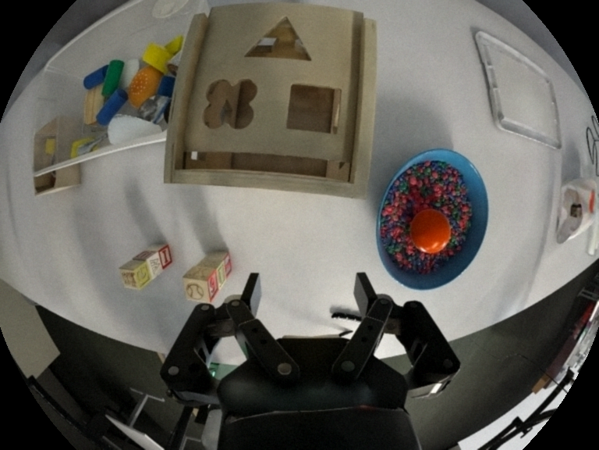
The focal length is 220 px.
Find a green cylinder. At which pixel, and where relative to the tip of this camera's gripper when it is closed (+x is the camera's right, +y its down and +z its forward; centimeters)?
[114, 78], offset (-29.9, -27.4, 2.1)

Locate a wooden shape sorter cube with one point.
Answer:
[278,91]

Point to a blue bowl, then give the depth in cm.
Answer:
[448, 276], 24.4 cm

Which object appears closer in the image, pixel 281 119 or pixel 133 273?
pixel 281 119

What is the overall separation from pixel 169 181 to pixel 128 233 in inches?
10.00

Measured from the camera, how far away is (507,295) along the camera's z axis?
33.3 centimetres

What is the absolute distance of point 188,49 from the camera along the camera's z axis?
0.107m

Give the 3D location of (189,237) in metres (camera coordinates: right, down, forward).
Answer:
(-0.160, 0.019, 0.289)

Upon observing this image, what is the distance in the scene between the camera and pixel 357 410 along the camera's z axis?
44 millimetres

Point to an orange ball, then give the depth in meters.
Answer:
(431,231), 0.207 meters

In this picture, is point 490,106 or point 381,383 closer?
point 381,383

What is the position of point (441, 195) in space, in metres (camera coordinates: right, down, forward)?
(0.183, -0.038, 0.238)

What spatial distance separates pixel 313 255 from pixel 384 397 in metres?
0.235

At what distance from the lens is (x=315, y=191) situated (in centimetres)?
13.5

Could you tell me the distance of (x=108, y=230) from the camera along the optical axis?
28.5 centimetres

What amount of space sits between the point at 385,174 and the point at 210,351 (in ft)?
0.898

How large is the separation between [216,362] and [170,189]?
0.333 meters

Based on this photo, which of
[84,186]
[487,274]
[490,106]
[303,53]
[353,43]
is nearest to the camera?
[353,43]

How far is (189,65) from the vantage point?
4.41 inches

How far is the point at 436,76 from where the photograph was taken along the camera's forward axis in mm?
232

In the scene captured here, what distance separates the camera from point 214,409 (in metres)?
0.313
